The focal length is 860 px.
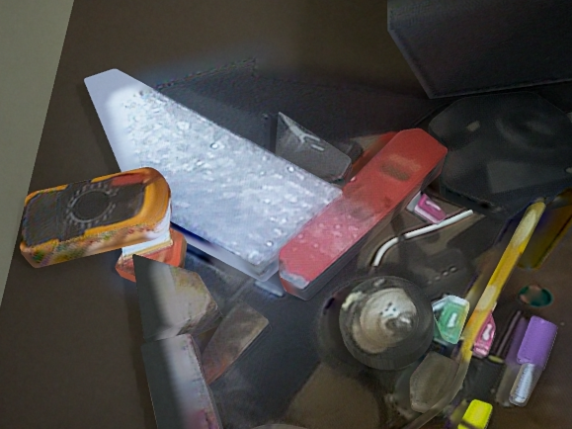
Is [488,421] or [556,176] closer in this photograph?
[488,421]

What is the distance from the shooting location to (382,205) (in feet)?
2.185

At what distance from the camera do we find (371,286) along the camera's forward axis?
636mm

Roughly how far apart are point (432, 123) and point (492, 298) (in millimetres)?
165

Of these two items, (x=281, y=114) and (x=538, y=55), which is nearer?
(x=538, y=55)

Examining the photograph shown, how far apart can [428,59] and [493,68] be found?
64 mm

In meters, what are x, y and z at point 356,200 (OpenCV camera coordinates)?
(0.055, -0.011, 0.673)

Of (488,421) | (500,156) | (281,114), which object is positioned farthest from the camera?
(281,114)

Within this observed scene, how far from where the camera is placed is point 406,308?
0.614 meters

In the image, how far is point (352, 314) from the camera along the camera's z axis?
2.053ft

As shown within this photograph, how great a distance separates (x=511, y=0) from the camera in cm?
60.9

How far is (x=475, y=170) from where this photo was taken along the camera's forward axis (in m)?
0.670

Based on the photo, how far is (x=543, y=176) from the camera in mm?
656

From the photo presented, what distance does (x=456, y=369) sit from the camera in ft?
1.940

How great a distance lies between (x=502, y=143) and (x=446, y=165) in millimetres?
48

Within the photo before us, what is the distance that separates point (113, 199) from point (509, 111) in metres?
0.330

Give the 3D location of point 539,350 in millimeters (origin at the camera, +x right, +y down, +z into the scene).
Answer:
(176, 94, 595)
